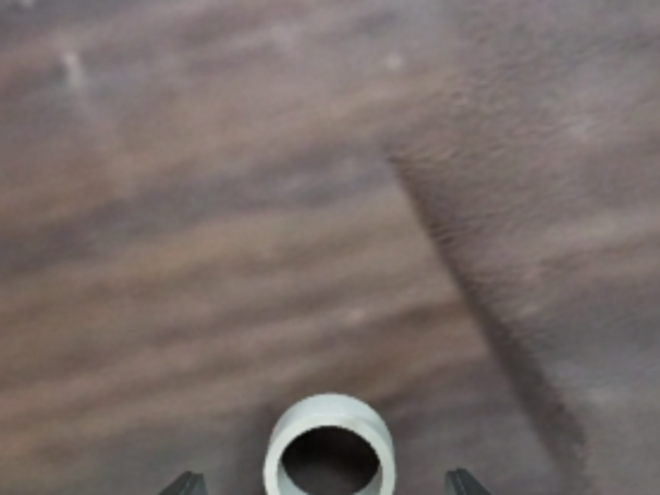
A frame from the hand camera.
- how far is it the point at (407, 467) to the pipe ring near (326, 407)
Measure in m. Roughly is fine. Leave out the unit.
= 0.02
- Where along the depth axis is the point at (407, 467), counting from the camera? Measure in m. Roughly is fine. Leave out the unit.
= 0.17
- Compute the depth of the point at (56, 13) in camera coordinates. Measure in m. Roughly is fine. Leave out the unit.
= 0.16
- how far apart the point at (338, 190) and the point at (539, 240)
Measure in m. Roughly is fine. Leave out the unit.
= 0.03
